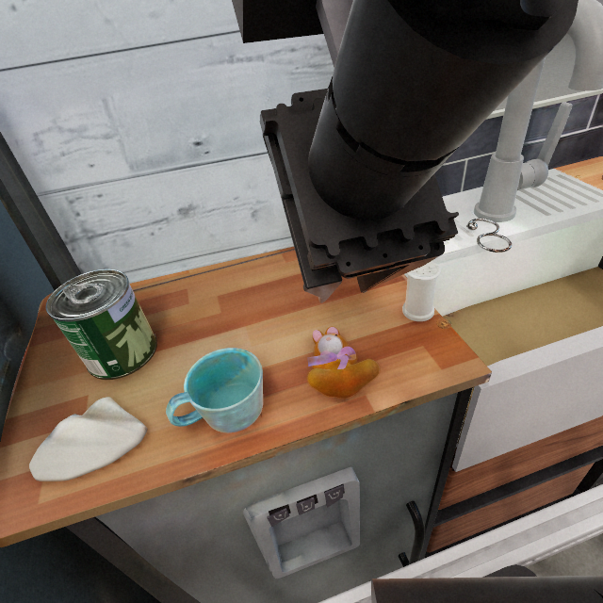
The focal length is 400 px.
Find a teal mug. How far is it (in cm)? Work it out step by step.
Position in the image: (235, 379)
Opposite edges: (211, 427), (222, 348)
Size in pixels = sqrt((222 - 211)^2 + (427 - 348)^2) = 80 px
Actual size: about 6.0 cm
Distance = focal length * actual size / size in pixels = 400 * 6.0 / 80 = 30.0 cm
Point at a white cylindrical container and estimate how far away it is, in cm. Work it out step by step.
Position in the image: (419, 300)
Opposite edges: (407, 288), (434, 292)
Size in pixels = sqrt((434 - 407)^2 + (292 - 288)^2) = 27 px
Actual size: about 2.4 cm
Distance = focal length * actual size / size in pixels = 400 * 2.4 / 27 = 35.6 cm
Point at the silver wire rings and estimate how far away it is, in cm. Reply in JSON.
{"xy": [471, 226], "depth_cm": 47.6}
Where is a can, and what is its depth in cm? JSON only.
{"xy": [102, 337], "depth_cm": 32.8}
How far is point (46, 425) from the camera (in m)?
0.328
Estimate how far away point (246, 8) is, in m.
0.180
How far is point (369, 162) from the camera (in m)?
0.149
